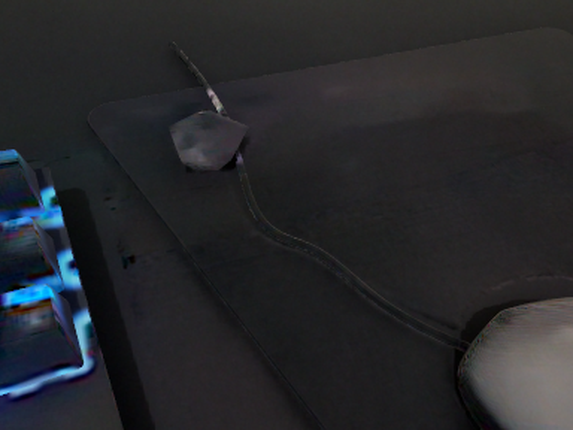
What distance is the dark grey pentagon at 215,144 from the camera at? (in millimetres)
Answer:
175
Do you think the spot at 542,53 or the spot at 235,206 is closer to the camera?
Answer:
spot at 235,206
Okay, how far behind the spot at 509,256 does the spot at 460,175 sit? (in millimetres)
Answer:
29
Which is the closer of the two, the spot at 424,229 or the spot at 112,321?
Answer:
spot at 112,321
